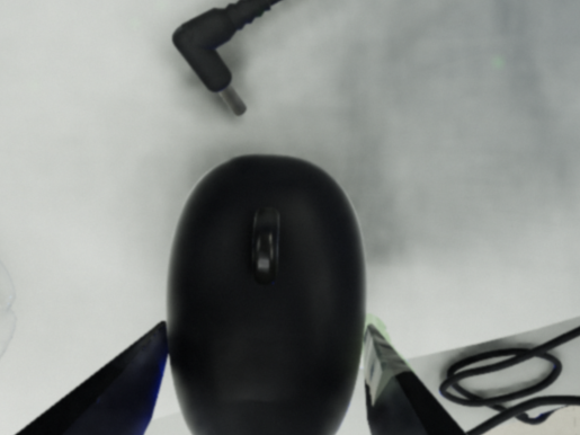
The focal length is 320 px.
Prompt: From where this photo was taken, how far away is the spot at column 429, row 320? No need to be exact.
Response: 0.14 m.

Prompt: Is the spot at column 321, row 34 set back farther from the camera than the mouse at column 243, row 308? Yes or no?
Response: Yes.

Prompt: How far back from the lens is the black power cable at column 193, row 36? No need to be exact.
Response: 0.09 m.

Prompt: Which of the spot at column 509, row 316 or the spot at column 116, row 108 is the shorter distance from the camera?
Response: The spot at column 116, row 108.

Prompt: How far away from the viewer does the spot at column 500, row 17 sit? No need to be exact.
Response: 0.10 m.

